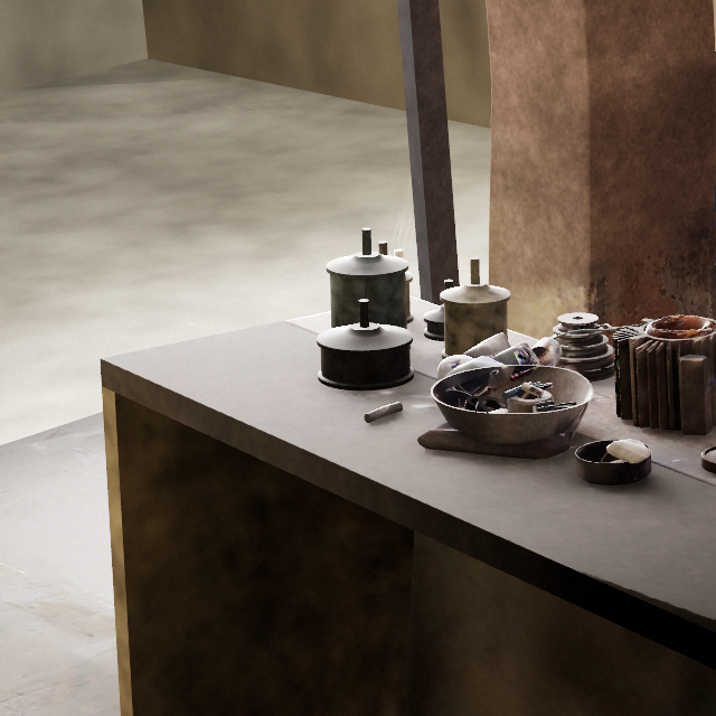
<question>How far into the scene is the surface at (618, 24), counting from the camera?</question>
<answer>4.72 meters.</answer>
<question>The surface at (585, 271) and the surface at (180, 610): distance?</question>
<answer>1.05 meters.</answer>
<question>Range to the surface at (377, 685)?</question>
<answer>4.49 meters.</answer>
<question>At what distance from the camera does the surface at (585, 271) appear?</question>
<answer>4.82 meters.</answer>
